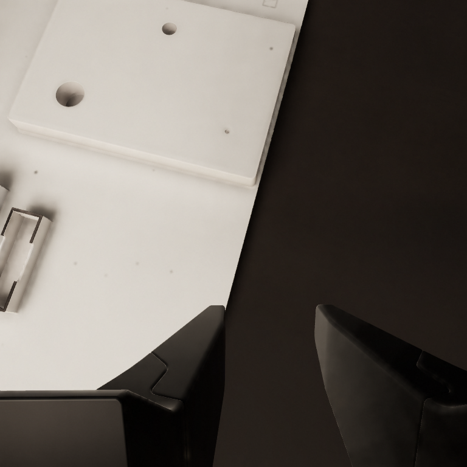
Query: What's the planar correction from the current tool axis to the surface at 79,35? Round it. Reply in plain English.
Result: 0.10 m to the left and 0.10 m up in the gripper's frame.
Query: What's the planar correction from the current tool axis to the surface at 55,368? Round it. Reply in plain English.
Result: 0.10 m to the left and 0.08 m down in the gripper's frame.
Query: Euclidean distance, fingertips → the surface at 392,280? Round it. Tell me briefly.
Result: Around 0.15 m, I'd say.
Query: Camera-to-surface at 55,368 range? Round it. Tell me briefly.
Result: Maybe 0.22 m.
